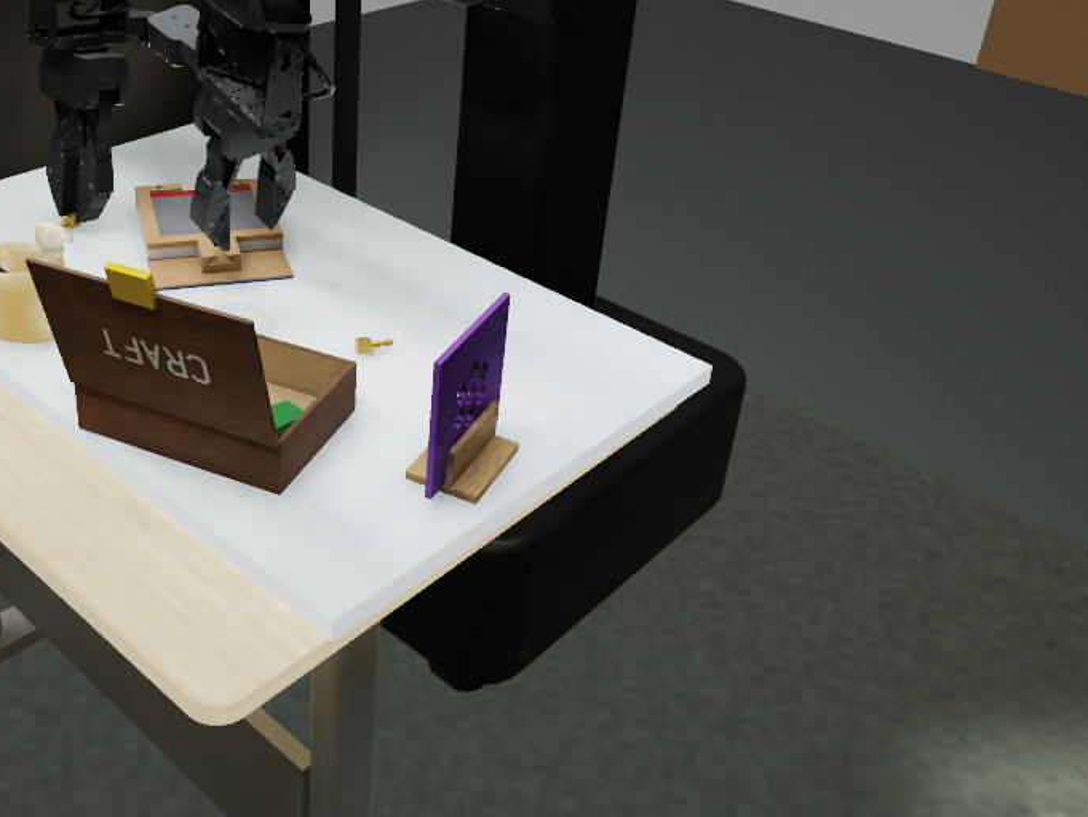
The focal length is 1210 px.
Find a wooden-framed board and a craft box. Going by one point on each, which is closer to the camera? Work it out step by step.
Wooden-framed board: at (258, 261), depth ≈ 128.7 cm
Craft box: at (221, 416), depth ≈ 93.4 cm
Comparison: 93.4 < 128.7
Closer: craft box
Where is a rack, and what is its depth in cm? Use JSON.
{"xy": [491, 450], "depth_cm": 101.2}
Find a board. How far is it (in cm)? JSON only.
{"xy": [488, 333], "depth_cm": 96.4}
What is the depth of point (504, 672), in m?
1.521
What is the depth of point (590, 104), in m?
1.567
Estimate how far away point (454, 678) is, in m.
1.560
